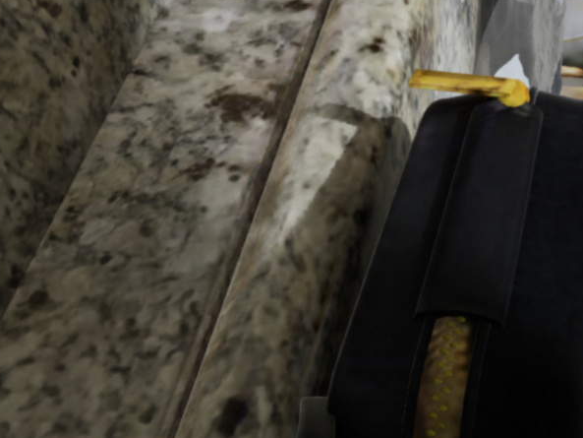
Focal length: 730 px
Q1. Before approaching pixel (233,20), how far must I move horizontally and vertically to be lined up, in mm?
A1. 73mm to the left and 103mm up in the end effector's frame.

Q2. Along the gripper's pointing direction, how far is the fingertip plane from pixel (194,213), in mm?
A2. Pixel (194,213): 93mm.

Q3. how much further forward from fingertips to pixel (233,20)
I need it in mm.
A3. Pixel (233,20): 162mm.

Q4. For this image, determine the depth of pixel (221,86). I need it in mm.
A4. Looks like 278mm.

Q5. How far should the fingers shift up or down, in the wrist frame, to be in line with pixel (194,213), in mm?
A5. About 35mm up.

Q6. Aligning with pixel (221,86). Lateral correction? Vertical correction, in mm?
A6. Approximately 75mm to the left and 77mm up.

